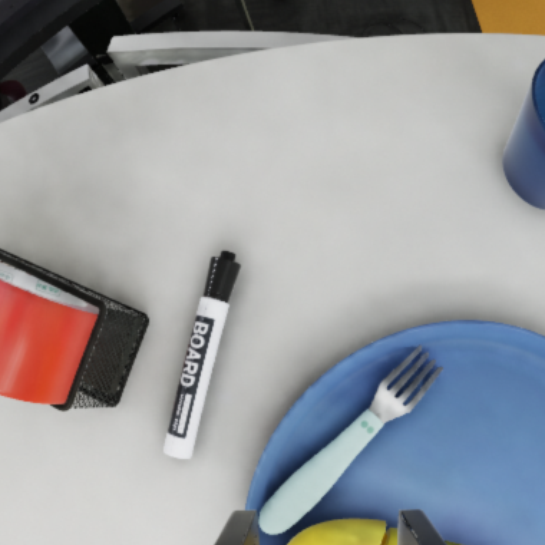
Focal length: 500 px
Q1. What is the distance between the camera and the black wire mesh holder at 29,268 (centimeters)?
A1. ~24.5 cm

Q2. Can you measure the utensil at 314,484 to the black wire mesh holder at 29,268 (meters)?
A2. ~0.193 m

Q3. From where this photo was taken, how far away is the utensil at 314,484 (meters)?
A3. ~0.247 m

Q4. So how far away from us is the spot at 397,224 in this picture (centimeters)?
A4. ~28.6 cm

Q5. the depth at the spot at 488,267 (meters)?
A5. ~0.273 m

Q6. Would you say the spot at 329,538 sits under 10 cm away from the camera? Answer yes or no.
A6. no

